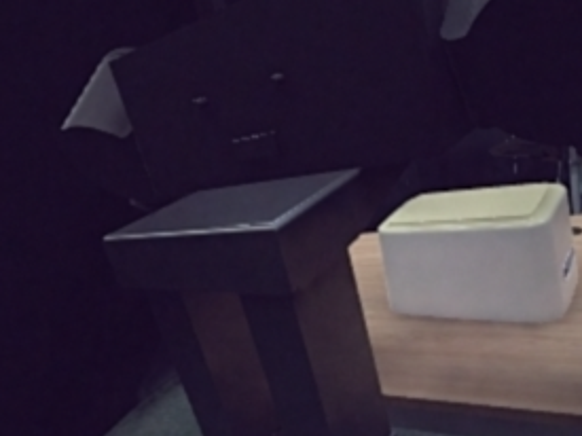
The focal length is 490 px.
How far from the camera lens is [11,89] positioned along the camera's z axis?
1.63 metres

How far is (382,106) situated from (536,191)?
53.5 cm

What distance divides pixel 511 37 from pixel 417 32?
0.04 m

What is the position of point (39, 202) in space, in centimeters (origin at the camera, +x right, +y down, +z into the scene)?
(-85.6, -4.8, 164.1)

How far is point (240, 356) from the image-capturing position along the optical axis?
373 millimetres

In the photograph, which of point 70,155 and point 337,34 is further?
point 70,155

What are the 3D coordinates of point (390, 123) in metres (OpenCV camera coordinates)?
(0.057, -0.053, 0.303)

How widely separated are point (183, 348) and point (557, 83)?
0.28m

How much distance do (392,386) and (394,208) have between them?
1671 mm

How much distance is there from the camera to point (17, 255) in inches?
61.83

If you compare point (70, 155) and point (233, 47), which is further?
point (70, 155)

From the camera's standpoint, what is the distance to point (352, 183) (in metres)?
0.32

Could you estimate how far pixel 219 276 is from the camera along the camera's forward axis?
0.28m

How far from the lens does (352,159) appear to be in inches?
12.77

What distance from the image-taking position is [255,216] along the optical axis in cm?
27.5

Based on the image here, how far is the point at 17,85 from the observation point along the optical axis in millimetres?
1650
